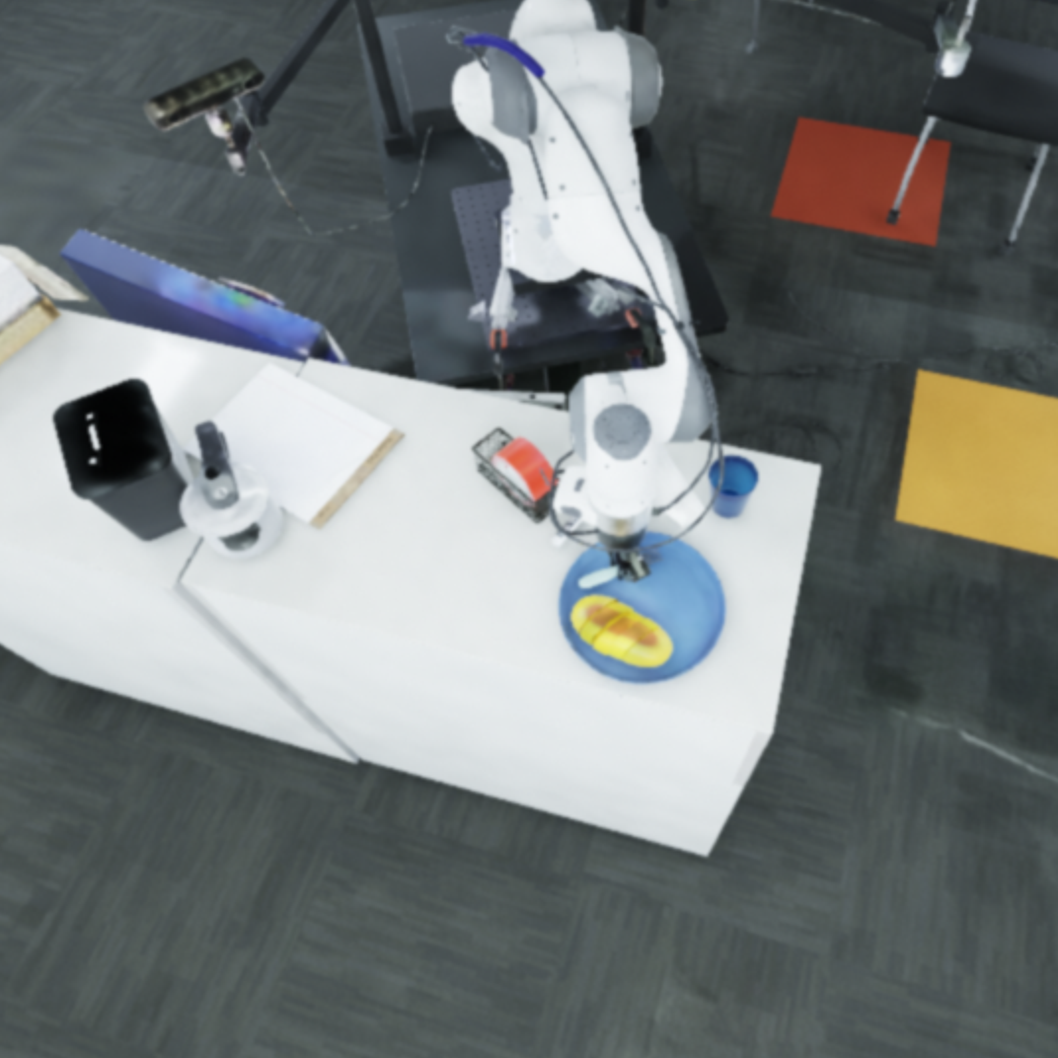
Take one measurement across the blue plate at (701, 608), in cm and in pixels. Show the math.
True size ~ 24.5 cm
Edge pixels: (560, 621), (725, 606)
Apparent size = sqrt((725 - 560)**2 + (621 - 606)**2) = 166 px
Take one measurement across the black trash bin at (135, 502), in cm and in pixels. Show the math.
True size ~ 16.0 cm
Edge pixels: (126, 529), (183, 450)
Apparent size = sqrt((183 - 126)**2 + (529 - 450)**2) = 97 px
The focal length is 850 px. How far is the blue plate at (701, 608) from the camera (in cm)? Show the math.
Depth = focal length * true size / apparent size = 850 * 24.5 / 166 = 125.5 cm
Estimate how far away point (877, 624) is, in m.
2.392
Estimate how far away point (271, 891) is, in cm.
207.4
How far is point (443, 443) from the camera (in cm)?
143.2
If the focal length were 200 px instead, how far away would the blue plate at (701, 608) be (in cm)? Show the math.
Depth = focal length * true size / apparent size = 200 * 24.5 / 166 = 29.5 cm
